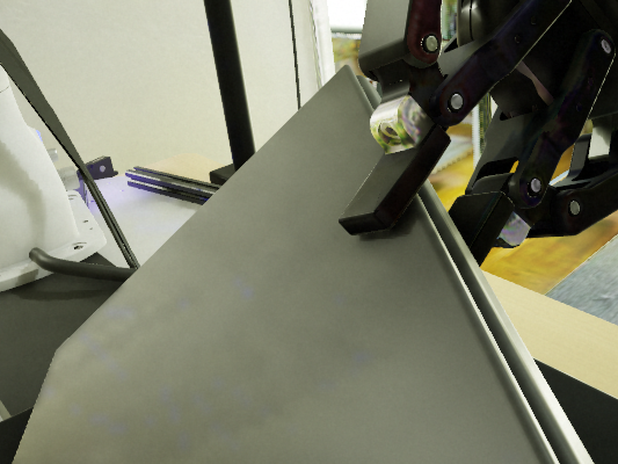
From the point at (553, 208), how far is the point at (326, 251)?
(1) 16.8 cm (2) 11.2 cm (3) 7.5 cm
(3)
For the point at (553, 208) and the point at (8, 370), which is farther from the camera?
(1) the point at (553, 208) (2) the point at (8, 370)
(2)
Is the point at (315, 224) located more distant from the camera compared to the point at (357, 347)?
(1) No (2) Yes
(2)
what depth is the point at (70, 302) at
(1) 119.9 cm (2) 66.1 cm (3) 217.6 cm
(2)
